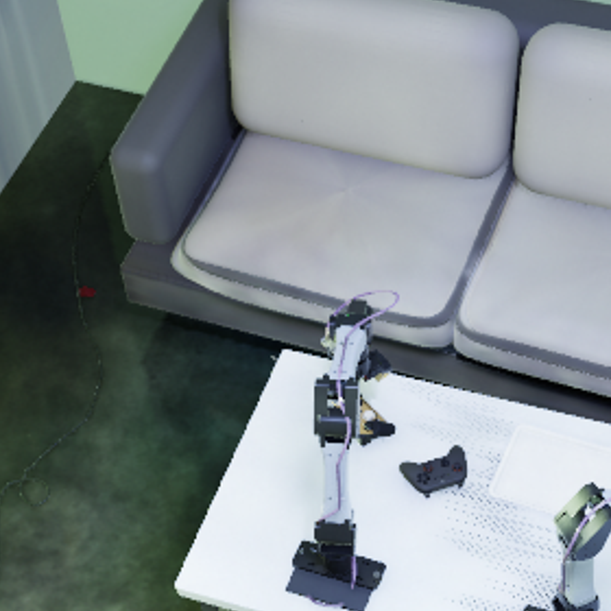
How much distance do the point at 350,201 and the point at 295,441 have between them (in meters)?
0.81

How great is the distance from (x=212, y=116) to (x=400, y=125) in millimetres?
553

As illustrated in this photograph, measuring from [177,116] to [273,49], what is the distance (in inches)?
11.99

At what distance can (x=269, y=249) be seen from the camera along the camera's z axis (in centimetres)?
470.7

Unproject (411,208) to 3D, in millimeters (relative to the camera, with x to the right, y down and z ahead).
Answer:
(270, -248, 4752)

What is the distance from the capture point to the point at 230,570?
158.20 inches

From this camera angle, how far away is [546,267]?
4.60m

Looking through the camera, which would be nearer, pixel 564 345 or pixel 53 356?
pixel 564 345

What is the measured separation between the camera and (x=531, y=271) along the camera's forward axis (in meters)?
4.60

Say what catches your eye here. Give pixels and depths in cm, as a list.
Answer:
- dark grey controller (435,474): 409.3 cm

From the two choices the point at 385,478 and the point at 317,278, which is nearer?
the point at 385,478

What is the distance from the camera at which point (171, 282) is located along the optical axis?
15.978ft

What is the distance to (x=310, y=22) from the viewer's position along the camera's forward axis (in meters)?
4.65

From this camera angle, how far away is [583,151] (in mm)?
4576

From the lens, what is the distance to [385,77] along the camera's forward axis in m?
4.66

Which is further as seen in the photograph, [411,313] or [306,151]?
[306,151]

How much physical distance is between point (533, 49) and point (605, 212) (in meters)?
0.48

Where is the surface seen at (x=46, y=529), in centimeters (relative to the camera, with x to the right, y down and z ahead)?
(-66.7, 57.7, 470.0)
